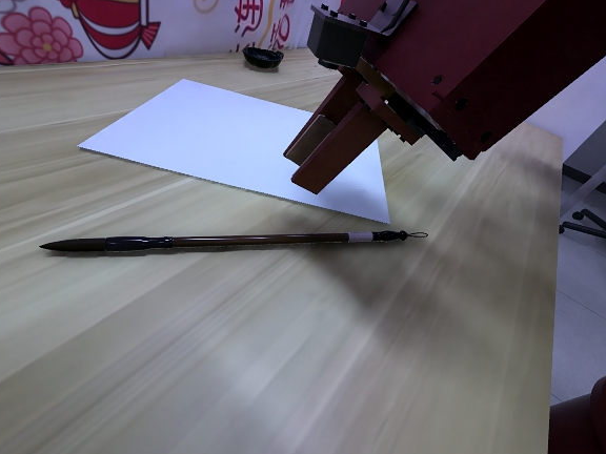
Find the distance between the black ink pot seen at column 271, row 63 and pixel column 342, row 191. Measure in centimeters. No need to be exact. Reply in plain English.
The direct distance between the black ink pot seen at column 271, row 63 and pixel column 342, row 191 works out to 34 cm.
Distance of the black ink pot seen at column 271, row 63 from the lens in centimeters? No need to be exact. Reply in plain English.
The camera's distance to the black ink pot seen at column 271, row 63 comes out to 48 cm.
i need the depth for the sumi brush seen at column 140, row 241
Measure in centimeters. No need to be exact. Reply in plain English.
Along the camera's viewing axis, the sumi brush seen at column 140, row 241 is 18 cm out.
